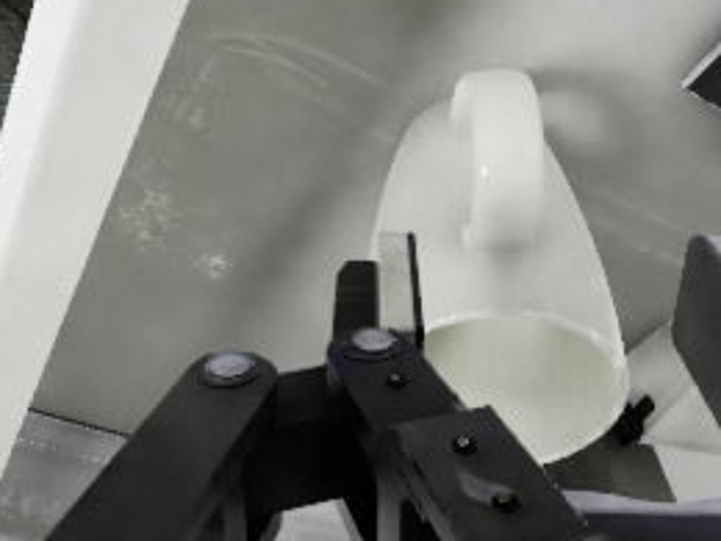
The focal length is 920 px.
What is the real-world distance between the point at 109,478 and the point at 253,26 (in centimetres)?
20.6

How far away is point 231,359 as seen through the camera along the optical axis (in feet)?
0.377

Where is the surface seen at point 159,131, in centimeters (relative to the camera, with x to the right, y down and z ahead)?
(-6.7, -4.6, 30.7)

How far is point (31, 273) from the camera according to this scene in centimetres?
17.0

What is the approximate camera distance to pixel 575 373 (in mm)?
267

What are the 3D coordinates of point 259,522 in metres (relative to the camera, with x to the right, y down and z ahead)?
(-0.013, 0.033, 0.118)

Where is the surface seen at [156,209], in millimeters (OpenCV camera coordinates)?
(-73, -22, 332)

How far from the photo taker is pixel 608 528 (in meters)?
0.090

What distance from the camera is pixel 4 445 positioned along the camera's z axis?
0.729 ft

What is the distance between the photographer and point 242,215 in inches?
13.13

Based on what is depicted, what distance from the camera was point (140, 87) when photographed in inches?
5.81

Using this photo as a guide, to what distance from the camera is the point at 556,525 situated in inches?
3.26

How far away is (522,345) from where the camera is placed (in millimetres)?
288
